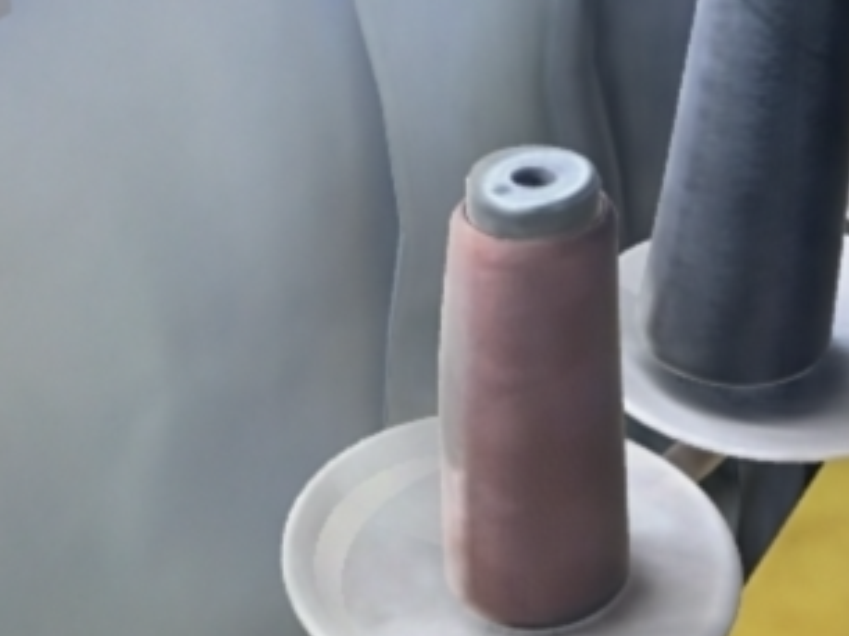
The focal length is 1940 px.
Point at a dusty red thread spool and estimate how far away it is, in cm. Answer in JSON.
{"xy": [536, 390], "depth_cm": 48.1}
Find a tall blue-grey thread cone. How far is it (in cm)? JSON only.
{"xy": [783, 229], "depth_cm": 56.9}
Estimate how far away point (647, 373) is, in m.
0.605
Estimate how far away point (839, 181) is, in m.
0.573
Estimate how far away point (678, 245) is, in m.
0.579
